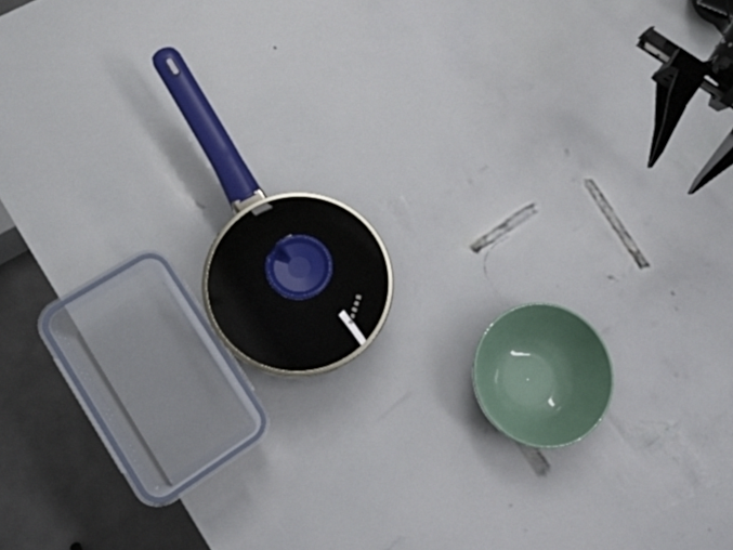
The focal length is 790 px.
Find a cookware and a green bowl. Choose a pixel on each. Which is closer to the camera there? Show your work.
Cookware: at (330, 283), depth ≈ 67.6 cm
Green bowl: at (536, 354), depth ≈ 77.1 cm
Compare the depths: 67.6 < 77.1
Closer: cookware
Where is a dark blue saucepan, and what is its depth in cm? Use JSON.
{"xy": [218, 141], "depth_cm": 70.1}
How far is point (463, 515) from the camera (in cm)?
72.5
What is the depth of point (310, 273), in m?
0.639
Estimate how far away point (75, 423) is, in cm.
139.6
